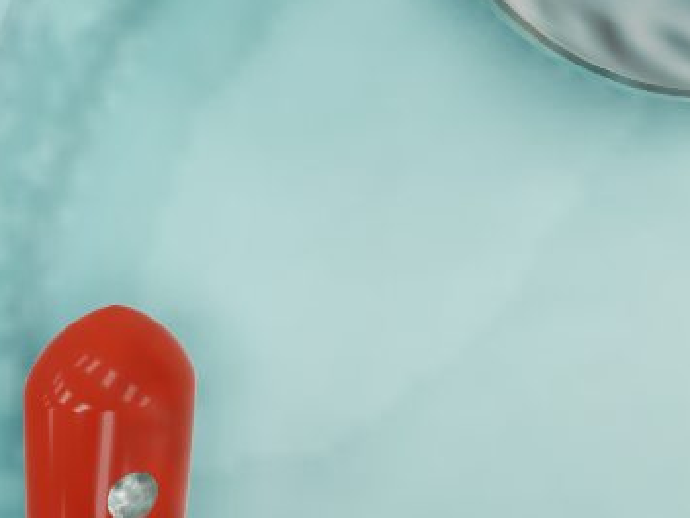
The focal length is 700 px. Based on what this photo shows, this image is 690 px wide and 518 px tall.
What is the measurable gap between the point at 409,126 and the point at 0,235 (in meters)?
0.047

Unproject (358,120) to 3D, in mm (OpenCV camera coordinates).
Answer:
(0, -15, 86)

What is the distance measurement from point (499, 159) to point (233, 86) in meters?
0.031

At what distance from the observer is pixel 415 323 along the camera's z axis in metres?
0.094

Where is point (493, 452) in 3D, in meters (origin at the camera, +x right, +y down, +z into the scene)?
(0.018, 0.026, 0.101)

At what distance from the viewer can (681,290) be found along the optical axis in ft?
0.338

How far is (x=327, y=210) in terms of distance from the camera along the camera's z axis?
0.087 meters

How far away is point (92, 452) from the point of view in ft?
0.188

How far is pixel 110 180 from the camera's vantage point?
0.079m

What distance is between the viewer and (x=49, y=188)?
7.6cm

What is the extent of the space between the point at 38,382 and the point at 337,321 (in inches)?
1.66

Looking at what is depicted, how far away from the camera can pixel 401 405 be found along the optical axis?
9.6 centimetres

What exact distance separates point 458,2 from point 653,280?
0.135 feet

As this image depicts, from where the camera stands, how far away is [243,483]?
0.092 m
